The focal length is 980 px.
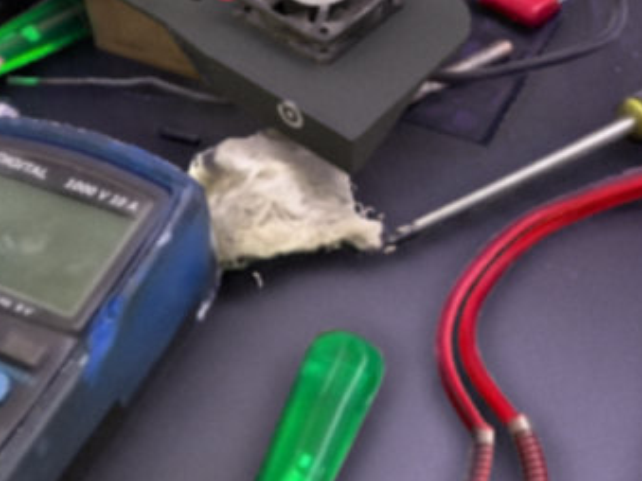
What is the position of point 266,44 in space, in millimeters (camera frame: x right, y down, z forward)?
(-17, -61, 303)

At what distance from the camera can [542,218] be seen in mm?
313

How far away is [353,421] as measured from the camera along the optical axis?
0.26 meters

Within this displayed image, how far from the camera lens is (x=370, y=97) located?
0.945 feet

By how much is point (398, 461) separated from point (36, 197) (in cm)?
12.1

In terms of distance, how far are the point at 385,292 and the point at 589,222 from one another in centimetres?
7.1

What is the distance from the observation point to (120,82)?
362mm

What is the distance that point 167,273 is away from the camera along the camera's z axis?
10.18 inches

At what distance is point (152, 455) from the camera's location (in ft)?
0.87

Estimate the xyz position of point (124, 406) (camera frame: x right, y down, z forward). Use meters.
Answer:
(-0.052, 0.043, 0.262)

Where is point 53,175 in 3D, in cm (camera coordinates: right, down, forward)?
(-7.5, -1.9, 27.4)

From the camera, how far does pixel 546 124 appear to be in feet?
1.13

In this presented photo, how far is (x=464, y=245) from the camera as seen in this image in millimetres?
310

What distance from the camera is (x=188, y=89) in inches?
14.09

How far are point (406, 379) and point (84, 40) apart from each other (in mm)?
199
